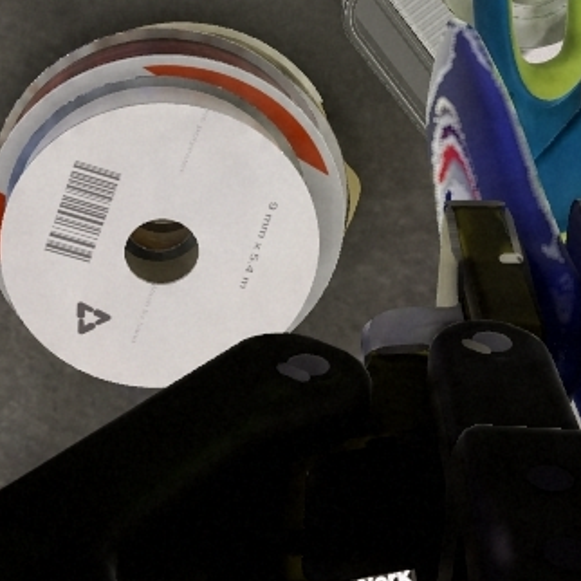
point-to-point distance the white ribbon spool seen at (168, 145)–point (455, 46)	4 in.
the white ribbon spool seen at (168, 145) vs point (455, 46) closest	Point (455, 46).
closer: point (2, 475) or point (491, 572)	Point (491, 572).
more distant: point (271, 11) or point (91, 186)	Point (271, 11).
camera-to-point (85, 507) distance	4 in.
